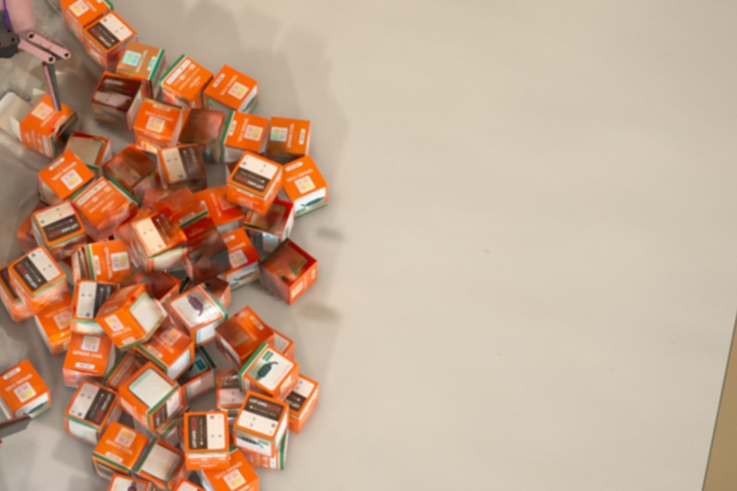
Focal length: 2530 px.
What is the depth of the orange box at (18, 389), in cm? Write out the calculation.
Actual size ≈ 6.6 cm
Opposite edges: (7, 370), (36, 417)
Size in pixels = √((36 − 7)² + (417 − 370)²) = 55 px
Distance = focal length × actual size ÷ size in pixels = 2530 × 6.6 ÷ 55 = 303.6 cm
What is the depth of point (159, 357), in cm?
283.9
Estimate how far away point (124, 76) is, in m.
3.103
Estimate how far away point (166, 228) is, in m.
2.871
